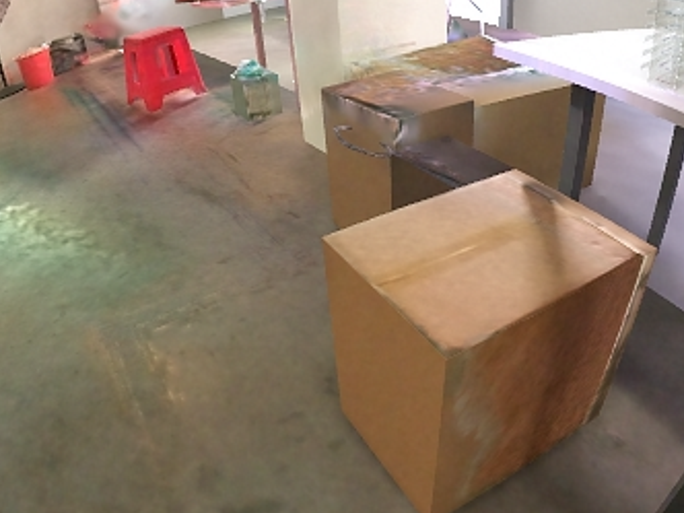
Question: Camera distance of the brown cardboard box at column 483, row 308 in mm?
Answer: 782 mm

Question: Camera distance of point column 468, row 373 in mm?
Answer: 753 mm

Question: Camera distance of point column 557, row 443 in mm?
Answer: 1097 mm

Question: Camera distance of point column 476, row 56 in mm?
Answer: 1997 mm

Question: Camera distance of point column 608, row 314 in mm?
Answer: 899 mm

